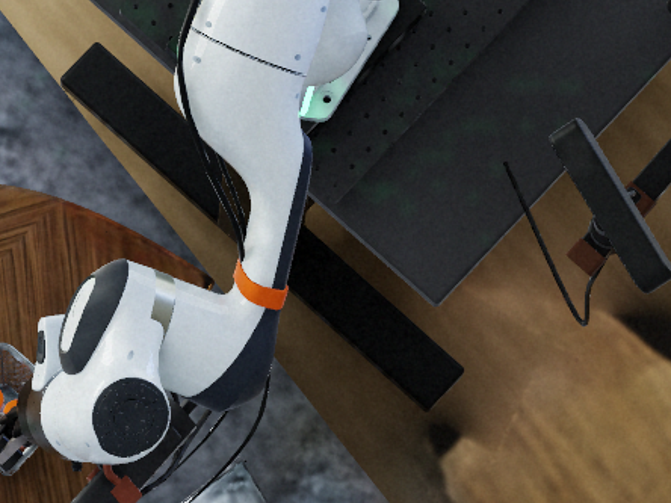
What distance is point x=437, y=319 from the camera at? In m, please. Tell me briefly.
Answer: About 5.69 m.
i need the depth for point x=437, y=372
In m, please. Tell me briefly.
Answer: The camera is 5.61 m from point x=437, y=372.
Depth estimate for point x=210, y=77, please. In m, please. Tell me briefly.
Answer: Approximately 4.09 m.
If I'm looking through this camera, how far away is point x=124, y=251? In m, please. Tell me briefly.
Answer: I'd say 4.63 m.
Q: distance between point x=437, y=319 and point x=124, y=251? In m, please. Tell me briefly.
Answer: It's about 1.11 m.
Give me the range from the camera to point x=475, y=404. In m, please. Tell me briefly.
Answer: The camera is 5.67 m from point x=475, y=404.
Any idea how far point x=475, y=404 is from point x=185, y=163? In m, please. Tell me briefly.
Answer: Approximately 0.45 m.
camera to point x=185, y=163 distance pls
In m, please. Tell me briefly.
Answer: Maybe 5.66 m.
